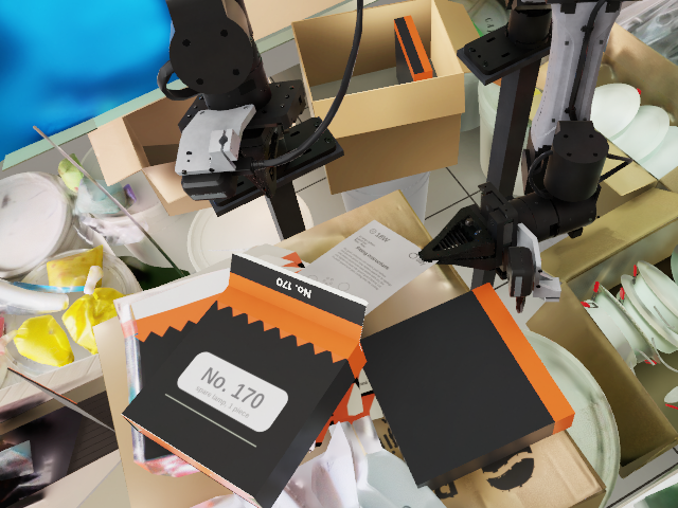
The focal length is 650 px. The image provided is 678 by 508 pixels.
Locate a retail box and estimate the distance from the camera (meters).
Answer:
(417, 70), 1.383 meters

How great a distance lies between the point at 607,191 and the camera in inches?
53.80

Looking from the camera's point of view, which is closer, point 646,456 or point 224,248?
point 646,456

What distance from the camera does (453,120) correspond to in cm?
147.3

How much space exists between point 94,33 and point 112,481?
34.04 inches

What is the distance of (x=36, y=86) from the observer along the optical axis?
52.65 inches

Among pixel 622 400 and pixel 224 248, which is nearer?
pixel 622 400

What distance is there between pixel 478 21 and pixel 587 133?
54.48 inches

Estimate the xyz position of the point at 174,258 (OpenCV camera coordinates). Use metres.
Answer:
(-0.478, 0.014, 1.888)

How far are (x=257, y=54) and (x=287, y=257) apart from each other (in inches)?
14.81

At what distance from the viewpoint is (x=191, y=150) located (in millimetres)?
524

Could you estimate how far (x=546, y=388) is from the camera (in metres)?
0.691

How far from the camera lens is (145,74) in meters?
1.442

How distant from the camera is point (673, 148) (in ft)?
4.247

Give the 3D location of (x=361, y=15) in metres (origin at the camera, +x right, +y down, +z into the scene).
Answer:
(0.019, -0.199, 0.542)

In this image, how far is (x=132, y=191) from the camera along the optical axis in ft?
5.606

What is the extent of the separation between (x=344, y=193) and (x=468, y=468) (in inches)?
45.70

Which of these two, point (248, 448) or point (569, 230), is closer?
point (248, 448)
